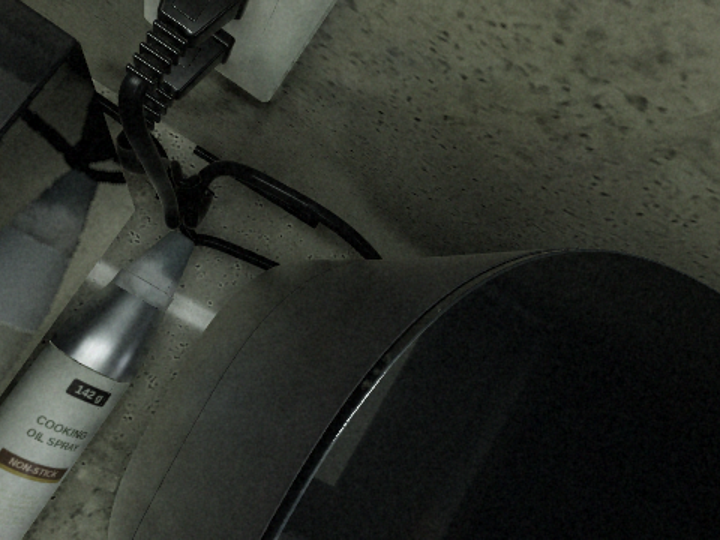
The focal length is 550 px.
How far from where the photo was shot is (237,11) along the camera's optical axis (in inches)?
7.23

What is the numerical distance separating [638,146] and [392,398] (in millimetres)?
108

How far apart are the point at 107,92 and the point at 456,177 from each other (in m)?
0.268

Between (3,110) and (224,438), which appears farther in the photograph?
(224,438)

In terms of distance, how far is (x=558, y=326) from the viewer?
134mm

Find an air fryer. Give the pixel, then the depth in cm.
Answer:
(125, 509), 28.7 cm

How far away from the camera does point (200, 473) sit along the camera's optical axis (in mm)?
190

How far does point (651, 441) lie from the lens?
144 millimetres

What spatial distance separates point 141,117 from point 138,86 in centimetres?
1.2

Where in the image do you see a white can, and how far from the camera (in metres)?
(9,476), 0.309 metres

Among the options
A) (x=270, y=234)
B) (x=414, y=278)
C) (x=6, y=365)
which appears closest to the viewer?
(x=414, y=278)

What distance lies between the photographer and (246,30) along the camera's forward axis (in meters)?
0.203

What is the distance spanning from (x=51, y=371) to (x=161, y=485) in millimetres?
129

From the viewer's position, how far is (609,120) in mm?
156

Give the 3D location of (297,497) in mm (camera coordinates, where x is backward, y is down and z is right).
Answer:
(-114, 47, -13)

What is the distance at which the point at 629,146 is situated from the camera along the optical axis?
0.162 m

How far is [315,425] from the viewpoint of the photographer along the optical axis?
0.128 metres

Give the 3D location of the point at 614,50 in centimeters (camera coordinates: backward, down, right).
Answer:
(-13.2, -5.5, 6.3)
